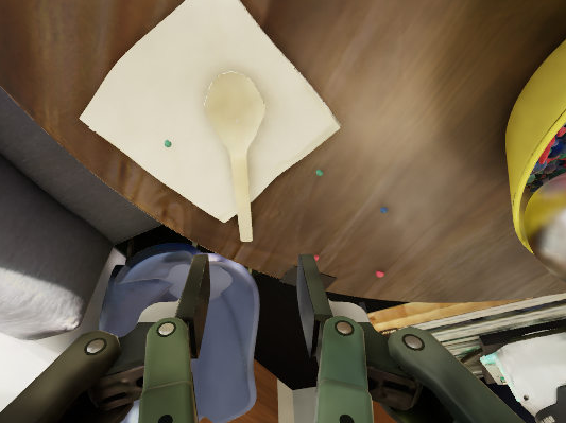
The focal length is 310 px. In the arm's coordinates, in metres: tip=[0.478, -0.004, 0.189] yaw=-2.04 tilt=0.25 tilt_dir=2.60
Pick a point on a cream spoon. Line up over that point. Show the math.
Cream spoon: at (249, 110)
Going straight down, the gripper lands at: (256, 152)
Offset right in the image ≈ -0.004 m
Offset up in the image ≈ 0.030 m
Image right, in the arm's axes = (cos(yaw), sin(yaw)) = (cos(-2.04), sin(-2.04)) = (-0.452, -0.892)
Image up, in the arm's axes = (-sin(yaw), cos(yaw)) = (0.892, -0.452)
Move = offset right × image right + offset up × image up = -0.004 × (-0.452, -0.892) + 0.030 × (0.892, -0.452) = (0.029, -0.010) m
Target = tip + move = (0.478, -0.004) + (0.029, -0.010) = (0.507, -0.014) m
Length of the move = √(0.029² + (-0.010)²) = 0.031 m
Already lined up (within 0.02 m)? 0.031 ≥ 0.02, so no
